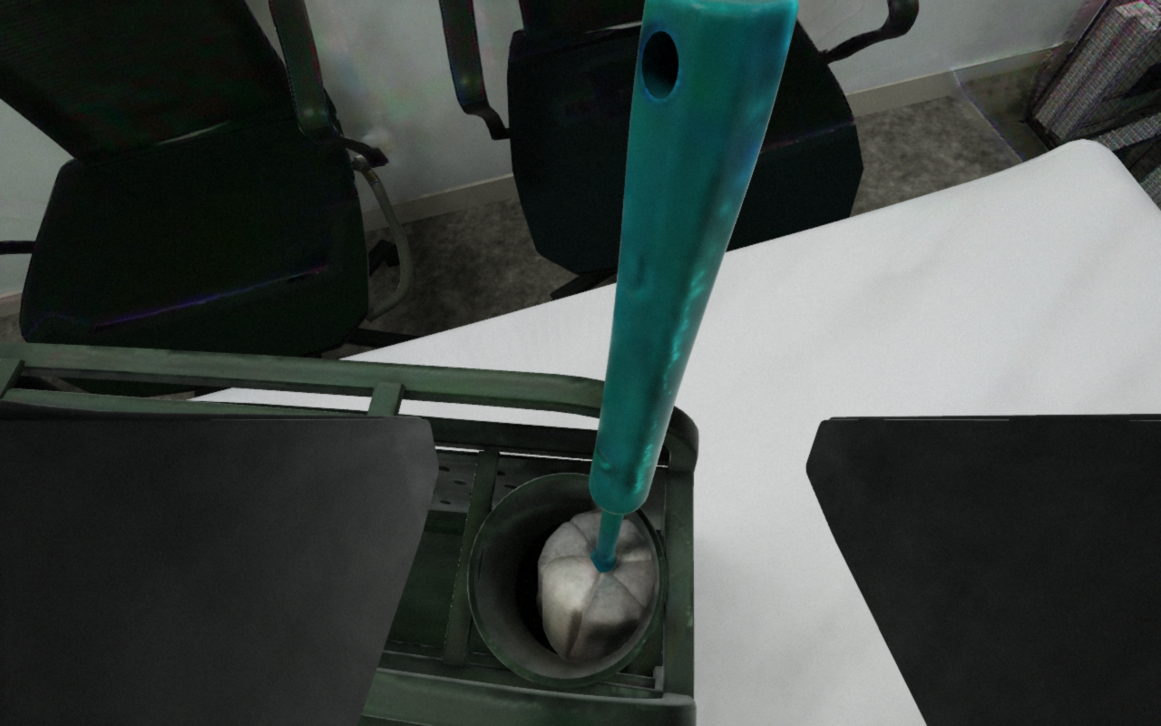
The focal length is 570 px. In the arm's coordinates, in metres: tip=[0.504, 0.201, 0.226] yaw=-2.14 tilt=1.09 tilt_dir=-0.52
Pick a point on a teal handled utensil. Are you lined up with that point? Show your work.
Teal handled utensil: pixel (687, 155)
Spot straight below the gripper: (635, 560)
Gap right in the picture ≈ 0.013 m
Gap up in the picture ≈ 0.043 m
Picture right, in the arm's axes = (cos(yaw), sin(yaw)) = (cos(-2.14), sin(-2.14)) = (-0.539, -0.842)
Picture up, in the arm's axes = (-sin(yaw), cos(yaw)) = (0.842, -0.539)
Move = gap right · picture right + gap up · picture up = 0.013 · (-0.539, -0.842) + 0.043 · (0.842, -0.539) = (0.029, -0.034) m
Target = tip + move = (0.504, 0.201) + (0.029, -0.034) = (0.533, 0.167) m
Length of the move = √(0.029² + (-0.034)²) = 0.045 m
Lined up (within 0.02 m)? 0.045 ≥ 0.02, so no
